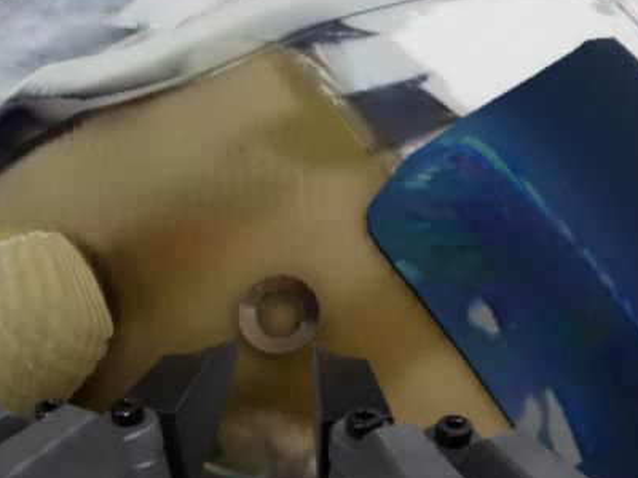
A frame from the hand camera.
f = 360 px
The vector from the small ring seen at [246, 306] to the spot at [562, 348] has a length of six inches.
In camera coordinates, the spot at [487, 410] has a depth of five inches.
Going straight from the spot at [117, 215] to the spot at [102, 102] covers three inches.
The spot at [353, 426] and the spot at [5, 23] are nineteen inches apart.
